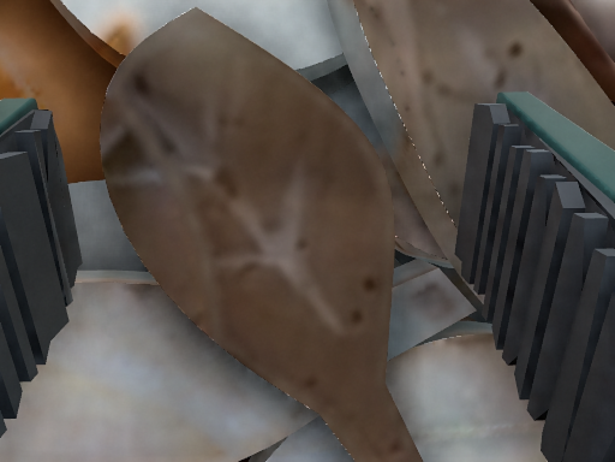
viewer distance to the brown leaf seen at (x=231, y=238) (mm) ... 89
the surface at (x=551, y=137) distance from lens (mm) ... 63
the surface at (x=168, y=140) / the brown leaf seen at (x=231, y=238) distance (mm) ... 17
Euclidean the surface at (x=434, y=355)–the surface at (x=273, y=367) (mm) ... 34
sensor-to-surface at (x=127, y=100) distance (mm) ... 84
